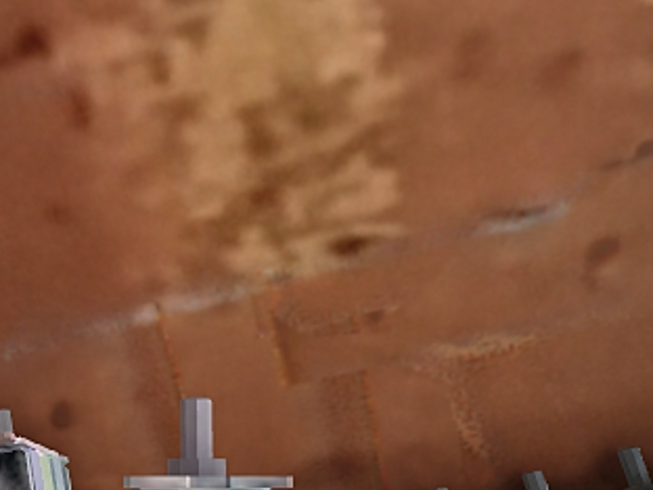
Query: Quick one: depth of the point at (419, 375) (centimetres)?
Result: Close to 21.8 centimetres.
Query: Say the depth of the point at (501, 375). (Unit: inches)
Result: I'd estimate 8.7 inches.
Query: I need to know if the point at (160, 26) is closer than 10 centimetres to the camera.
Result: no
